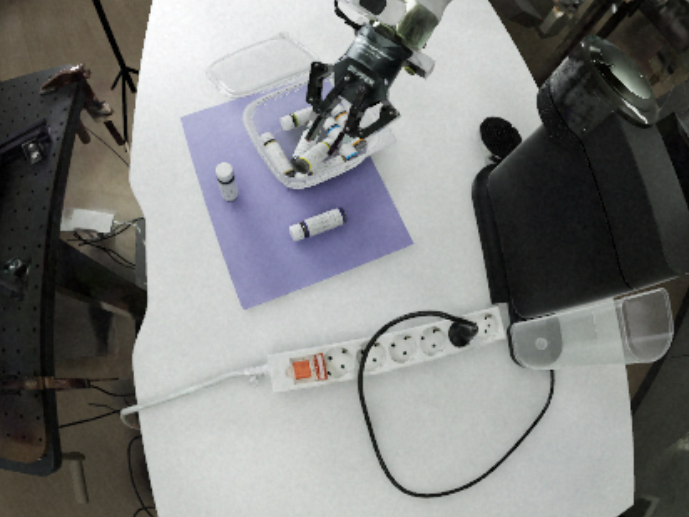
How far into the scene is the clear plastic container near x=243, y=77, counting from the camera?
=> 543 mm
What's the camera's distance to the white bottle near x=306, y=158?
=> 508 mm
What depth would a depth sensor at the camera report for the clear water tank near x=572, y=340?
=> 403 mm
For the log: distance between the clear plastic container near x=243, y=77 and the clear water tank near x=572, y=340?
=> 597 mm
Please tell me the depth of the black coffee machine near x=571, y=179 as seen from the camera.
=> 399 mm
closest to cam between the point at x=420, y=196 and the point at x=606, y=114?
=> the point at x=606, y=114
